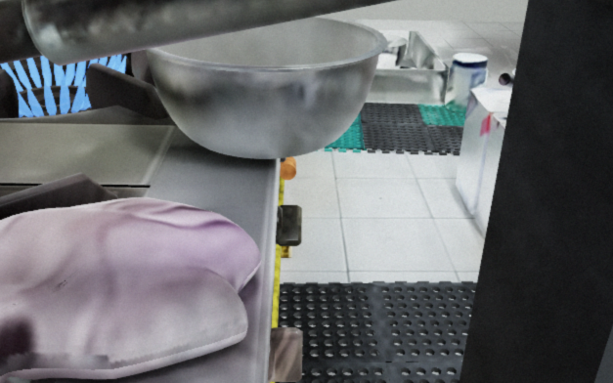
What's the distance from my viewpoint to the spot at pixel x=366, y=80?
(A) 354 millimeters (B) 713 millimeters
A
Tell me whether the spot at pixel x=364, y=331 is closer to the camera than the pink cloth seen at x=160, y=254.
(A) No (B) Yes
A
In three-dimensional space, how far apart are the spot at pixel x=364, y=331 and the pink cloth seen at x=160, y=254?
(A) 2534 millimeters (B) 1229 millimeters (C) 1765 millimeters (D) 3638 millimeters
B
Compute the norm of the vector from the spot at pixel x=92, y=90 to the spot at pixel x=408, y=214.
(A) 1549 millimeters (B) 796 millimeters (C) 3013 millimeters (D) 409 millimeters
A
